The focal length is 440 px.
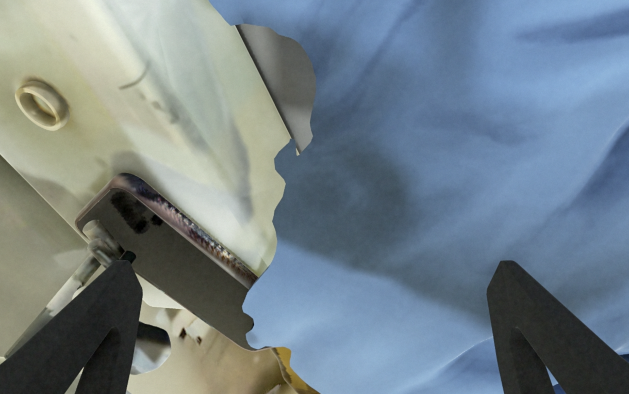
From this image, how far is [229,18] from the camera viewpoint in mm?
178

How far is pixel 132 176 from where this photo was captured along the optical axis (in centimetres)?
22.8

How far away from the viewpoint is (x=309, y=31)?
0.17 m

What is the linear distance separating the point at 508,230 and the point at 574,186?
0.081ft

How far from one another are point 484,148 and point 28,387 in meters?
0.12

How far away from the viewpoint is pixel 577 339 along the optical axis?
8.0 centimetres

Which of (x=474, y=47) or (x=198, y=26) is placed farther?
(x=198, y=26)

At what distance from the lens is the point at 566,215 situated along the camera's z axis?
5.73 inches

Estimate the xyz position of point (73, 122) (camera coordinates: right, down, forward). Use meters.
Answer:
(-0.119, -0.037, 0.218)

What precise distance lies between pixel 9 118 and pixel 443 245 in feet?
0.75

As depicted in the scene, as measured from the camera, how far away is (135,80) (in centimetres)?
18.5

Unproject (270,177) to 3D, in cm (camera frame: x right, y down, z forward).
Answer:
(-2.5, -1.1, 25.4)

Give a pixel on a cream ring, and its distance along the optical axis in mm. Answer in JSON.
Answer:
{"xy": [36, 115], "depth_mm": 217}

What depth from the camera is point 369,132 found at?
140mm

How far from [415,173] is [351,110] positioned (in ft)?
0.10

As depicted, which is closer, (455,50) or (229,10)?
(455,50)

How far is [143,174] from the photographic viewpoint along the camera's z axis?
23.0cm

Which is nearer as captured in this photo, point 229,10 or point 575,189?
point 575,189
